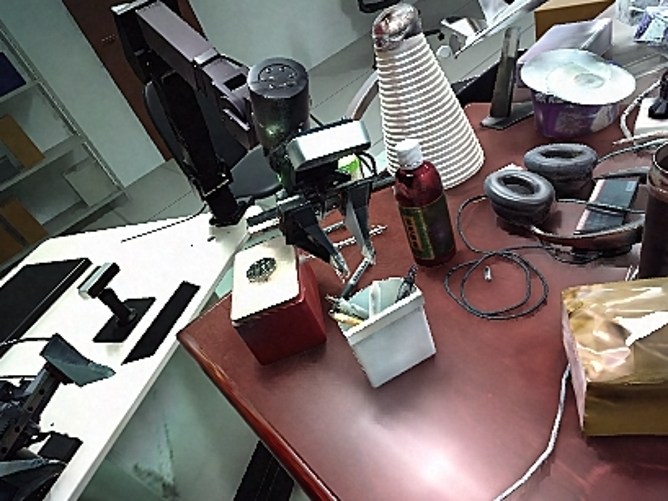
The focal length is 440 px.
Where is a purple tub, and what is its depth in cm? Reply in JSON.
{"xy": [577, 77], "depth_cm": 64.4}
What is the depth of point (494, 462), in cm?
38.5
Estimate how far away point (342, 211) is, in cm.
48.3
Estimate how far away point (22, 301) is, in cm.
100.2
